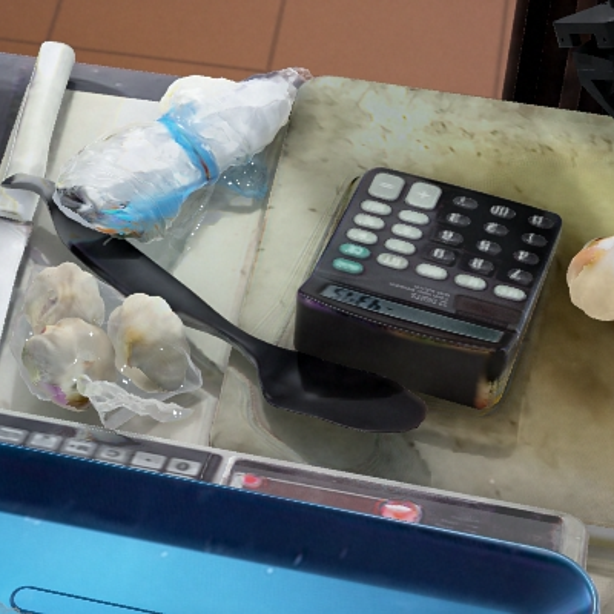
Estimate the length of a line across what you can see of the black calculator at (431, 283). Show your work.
Actual size ≈ 11.4 cm
Edges: (325, 247), (530, 317)
Apparent size = √((530 − 325)² + (317 − 247)²) = 217 px
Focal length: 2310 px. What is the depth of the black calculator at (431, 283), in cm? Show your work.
Distance from the camera = focal length × actual size / apparent size = 2310 × 11.4 / 217 = 121.4 cm
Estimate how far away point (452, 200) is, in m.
1.26
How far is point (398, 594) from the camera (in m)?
1.01
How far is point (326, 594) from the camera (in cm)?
101.5
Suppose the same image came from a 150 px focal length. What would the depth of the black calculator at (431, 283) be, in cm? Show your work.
Distance from the camera = focal length × actual size / apparent size = 150 × 11.4 / 217 = 7.9 cm
